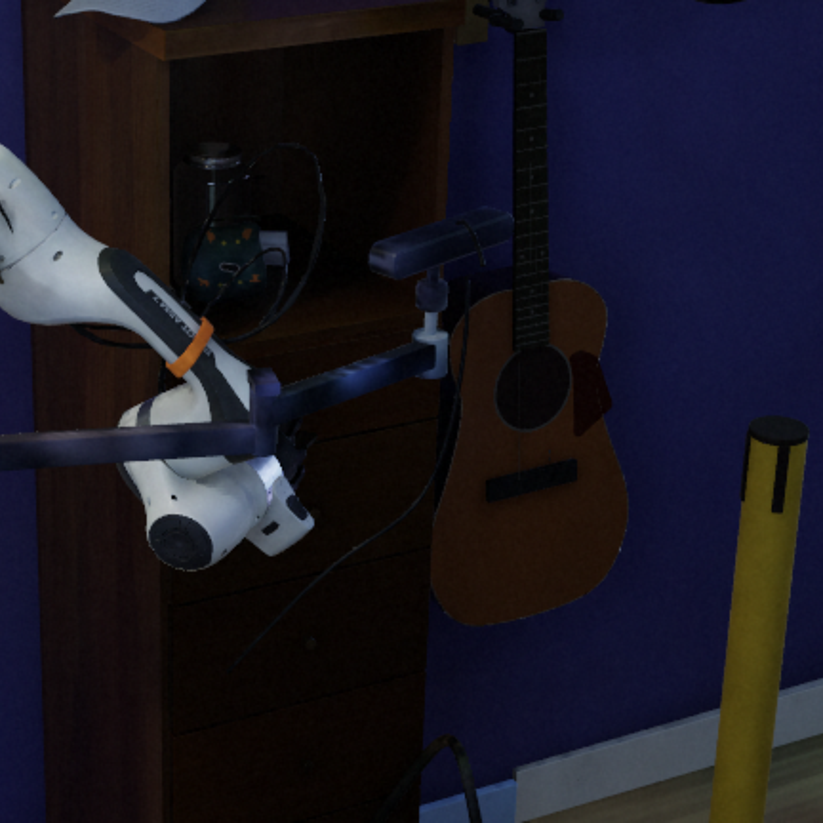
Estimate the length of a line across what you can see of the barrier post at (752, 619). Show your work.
Real span ≈ 6.7 cm
Opposite edges: (730, 617), (786, 623)
Span in pixels = √((786 - 730)² + (623 - 617)²) = 56 px
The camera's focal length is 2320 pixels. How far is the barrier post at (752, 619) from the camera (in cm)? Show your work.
Depth = focal length · real span / span in pixels = 2320 · 6.7 / 56 = 277.6 cm
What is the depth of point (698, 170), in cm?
342.3
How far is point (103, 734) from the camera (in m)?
2.986
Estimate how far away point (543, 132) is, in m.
3.099
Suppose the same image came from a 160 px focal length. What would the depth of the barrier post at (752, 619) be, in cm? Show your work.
Depth = focal length · real span / span in pixels = 160 · 6.7 / 56 = 19.1 cm
